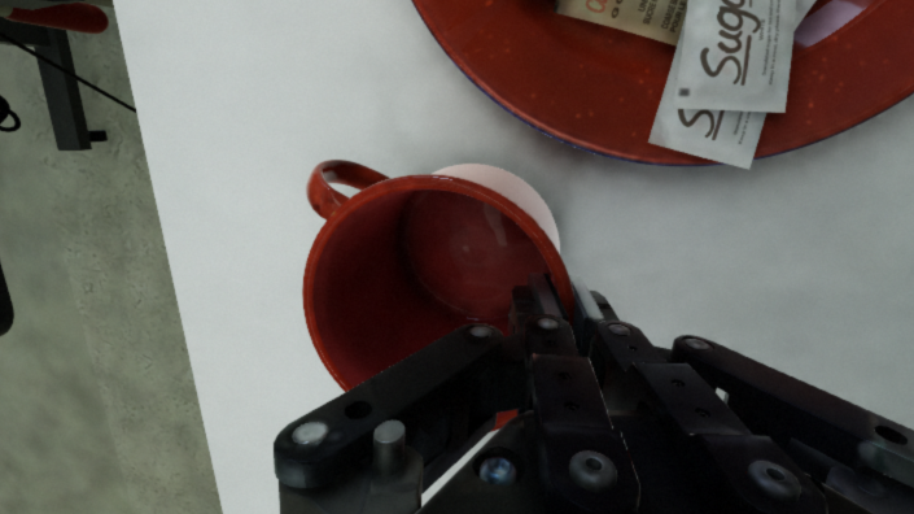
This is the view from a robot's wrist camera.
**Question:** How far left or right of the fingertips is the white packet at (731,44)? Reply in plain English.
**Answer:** The arm's lateral step to align the jaws with the white packet at (731,44) is 7.7 centimeters to the right.

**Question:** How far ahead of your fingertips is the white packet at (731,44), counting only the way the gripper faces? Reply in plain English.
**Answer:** Along the tool axis, the white packet at (731,44) sits beyond the tool tip by 4.1 centimeters.

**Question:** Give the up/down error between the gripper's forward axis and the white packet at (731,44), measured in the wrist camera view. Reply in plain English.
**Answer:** Viewed through the wrist-mounted camera, the white packet at (731,44) is displaced vertically from the gripper's boresight by 9.0 centimeters up.

